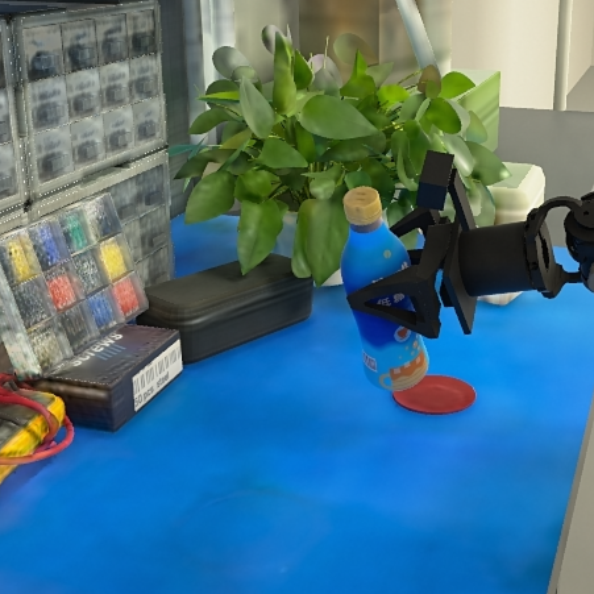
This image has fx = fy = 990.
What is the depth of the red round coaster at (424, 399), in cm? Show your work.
True span ~ 8.5 cm
Opposite edges: (392, 395), (475, 395)
Span in the image = 475 - 392 = 83 px
Distance from the camera = focal length * true span / span in the image = 990 * 8.5 / 83 = 101.4 cm
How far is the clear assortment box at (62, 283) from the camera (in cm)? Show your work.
True span ~ 13.8 cm
Opposite edges: (37, 218), (88, 348)
Span in the image = sqrt((88 - 37)**2 + (348 - 218)**2) = 140 px
Distance from the camera = focal length * true span / span in the image = 990 * 13.8 / 140 = 97.6 cm
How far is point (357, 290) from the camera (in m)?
0.826
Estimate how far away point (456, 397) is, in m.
1.016
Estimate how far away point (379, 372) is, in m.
0.893
